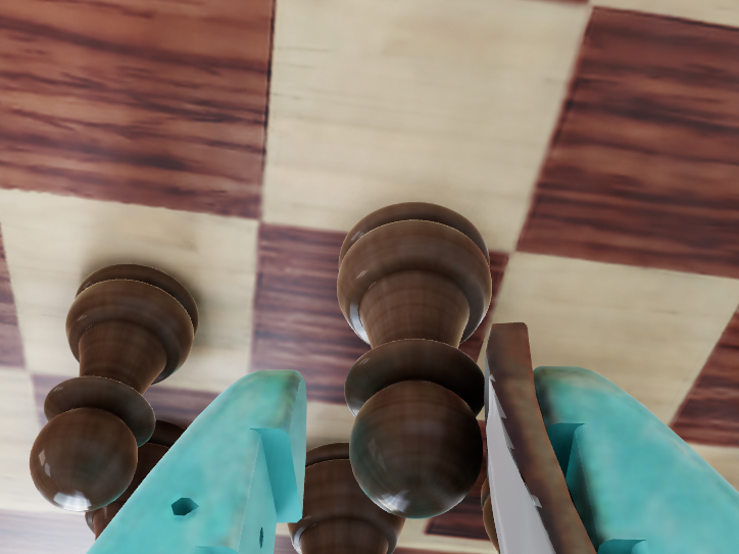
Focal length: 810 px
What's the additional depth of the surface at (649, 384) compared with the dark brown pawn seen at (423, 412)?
Approx. 5.1 cm
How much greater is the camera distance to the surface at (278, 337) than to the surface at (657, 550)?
Approx. 6.0 cm
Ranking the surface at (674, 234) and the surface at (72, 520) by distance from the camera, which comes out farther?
The surface at (72, 520)
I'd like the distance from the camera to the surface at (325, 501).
Approx. 11.4 cm
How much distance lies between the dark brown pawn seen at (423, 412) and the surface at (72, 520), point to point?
Approx. 9.7 cm
